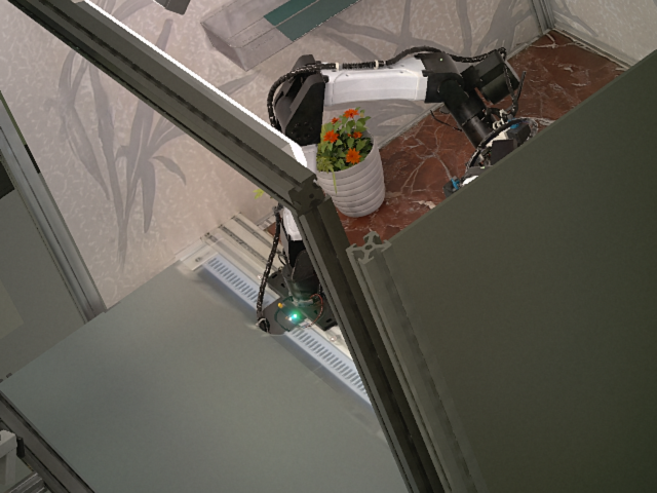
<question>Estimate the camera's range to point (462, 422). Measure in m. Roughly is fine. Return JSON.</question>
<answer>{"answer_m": 2.7}</answer>
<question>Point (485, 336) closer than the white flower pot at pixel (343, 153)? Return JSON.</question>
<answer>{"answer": true}</answer>
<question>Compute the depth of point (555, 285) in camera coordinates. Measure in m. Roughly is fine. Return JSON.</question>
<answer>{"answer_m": 2.7}</answer>
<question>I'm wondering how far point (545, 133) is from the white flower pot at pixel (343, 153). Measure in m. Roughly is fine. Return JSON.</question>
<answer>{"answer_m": 1.4}</answer>
